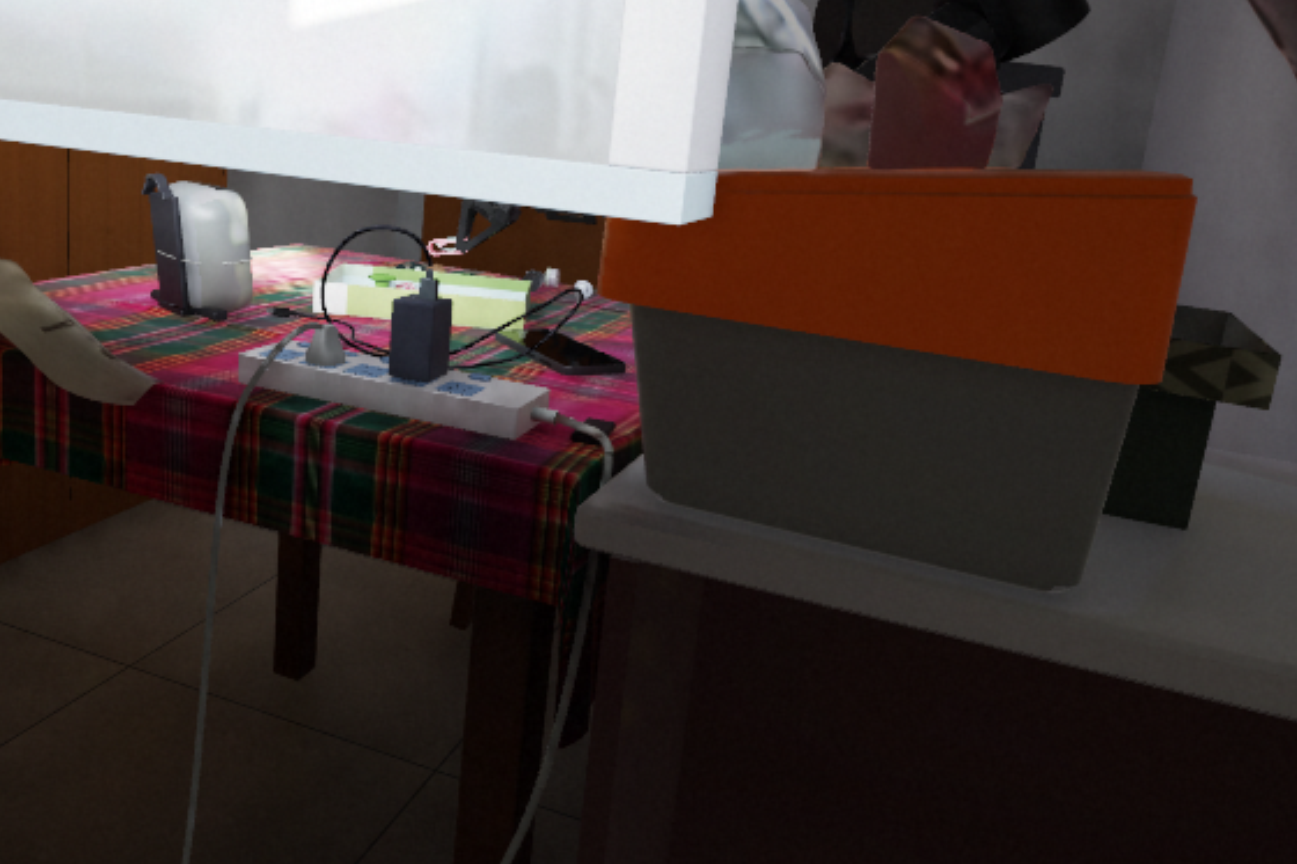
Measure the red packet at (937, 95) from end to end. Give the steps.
Physical span ≈ 9.2 cm
Edge pixels: (931, 168), (944, 25)
Span in the image = √((944 − 931)² + (168 − 25)²) = 144 px
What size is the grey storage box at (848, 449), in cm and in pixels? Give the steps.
Physical span ≈ 28.0 cm
Edge pixels: (639, 416), (1106, 491)
Span in the image = √((1106 − 639)² + (491 − 416)²) = 473 px
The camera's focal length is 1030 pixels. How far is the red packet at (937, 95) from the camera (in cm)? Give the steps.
Depth = focal length × physical span ÷ span in the image = 1030 × 9.2 ÷ 144 = 65.8 cm
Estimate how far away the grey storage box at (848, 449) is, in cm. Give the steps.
Depth = focal length × physical span ÷ span in the image = 1030 × 28.0 ÷ 473 = 61.0 cm
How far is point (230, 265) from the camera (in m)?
1.122
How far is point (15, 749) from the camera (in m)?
1.555
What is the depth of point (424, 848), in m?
1.427
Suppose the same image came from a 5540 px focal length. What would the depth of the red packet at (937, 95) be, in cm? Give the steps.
Depth = focal length × physical span ÷ span in the image = 5540 × 9.2 ÷ 144 = 353.9 cm
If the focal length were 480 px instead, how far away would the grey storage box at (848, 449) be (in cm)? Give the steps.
Depth = focal length × physical span ÷ span in the image = 480 × 28.0 ÷ 473 = 28.4 cm
